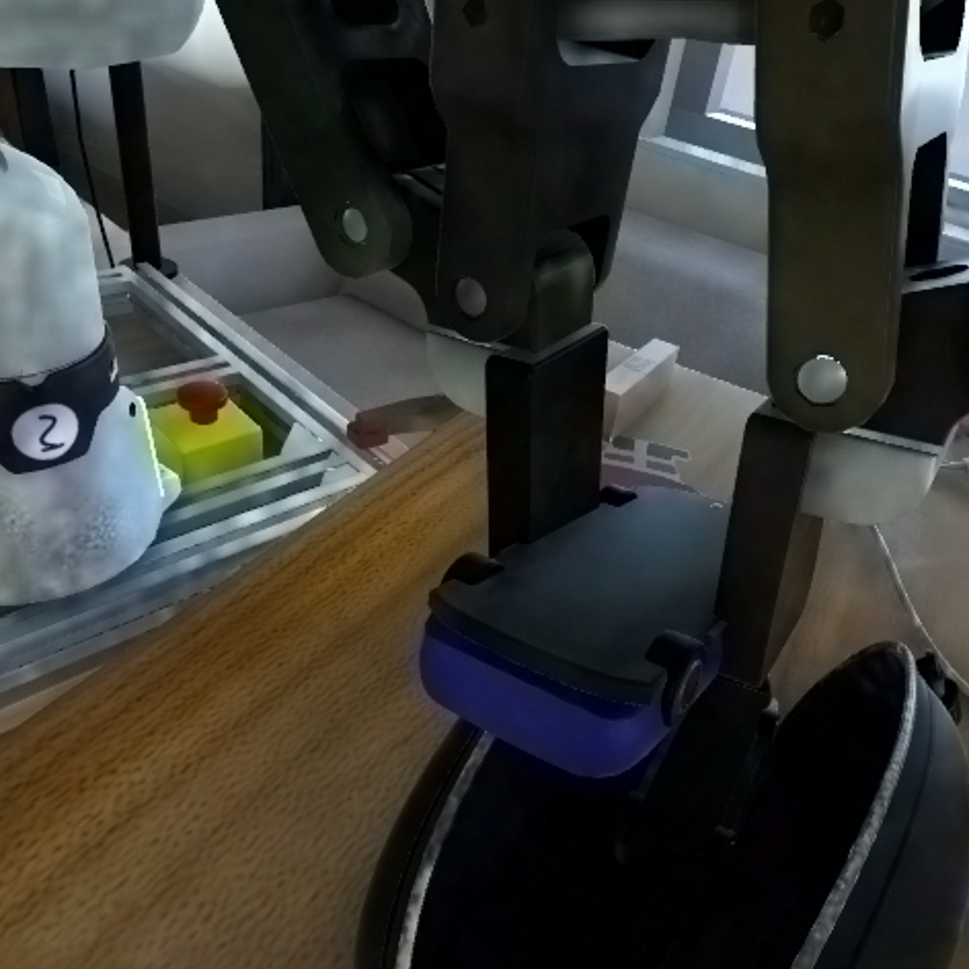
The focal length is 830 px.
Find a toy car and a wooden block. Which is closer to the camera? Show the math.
Toy car: pixel (623, 633), depth ≈ 9.5 cm
Wooden block: pixel (653, 358), depth ≈ 41.0 cm
Depths: 9.5 < 41.0
Closer to the camera: toy car
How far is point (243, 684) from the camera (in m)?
0.241
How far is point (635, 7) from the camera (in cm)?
7.7
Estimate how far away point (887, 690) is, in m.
0.225
